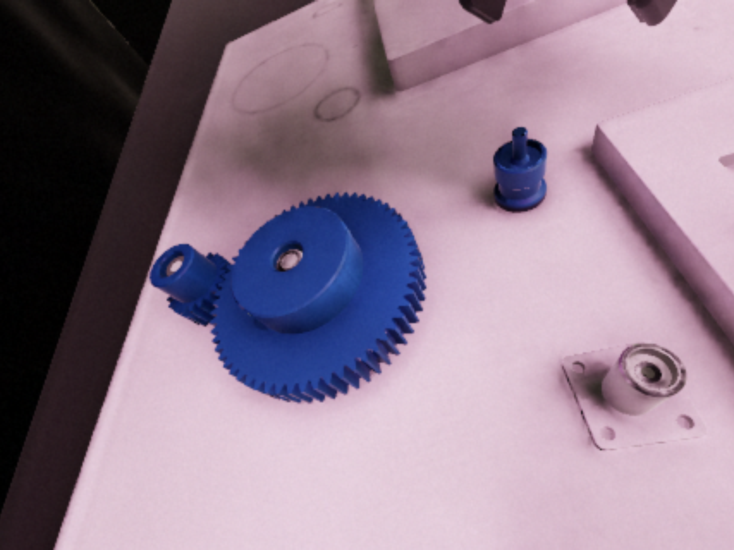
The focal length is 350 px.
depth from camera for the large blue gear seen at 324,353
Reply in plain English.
Measured from the camera, the large blue gear seen at 324,353 is 81 mm away.
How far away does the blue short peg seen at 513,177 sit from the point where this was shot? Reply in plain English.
The blue short peg seen at 513,177 appears at a camera distance of 85 mm.
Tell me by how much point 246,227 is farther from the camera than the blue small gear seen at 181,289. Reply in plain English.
In this image, point 246,227 is behind the blue small gear seen at 181,289 by roughly 33 mm.
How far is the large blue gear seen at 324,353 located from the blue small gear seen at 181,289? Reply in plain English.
The distance from the large blue gear seen at 324,353 to the blue small gear seen at 181,289 is 50 mm.
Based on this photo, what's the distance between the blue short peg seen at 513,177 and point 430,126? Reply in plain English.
A straight line from the blue short peg seen at 513,177 to point 430,126 would be 54 mm long.
